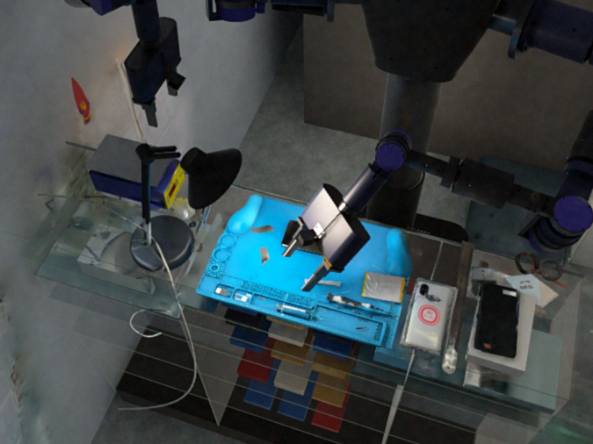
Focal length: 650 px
depth of the clear bag located at (437, 354) (feet) = 4.5
range to the white phone back shell located at (430, 334) (feet) = 4.5
distance camera to the white box located at (527, 313) (feet) = 4.5
the blue silicone repair mat located at (229, 270) z-depth (feet) = 4.9
measured depth of the surface at (119, 149) (feet) = 5.2
the black phone panel located at (493, 326) camera distance (feet) = 4.5
less depth (the surface at (329, 215) vs the surface at (488, 80)) = surface at (329, 215)
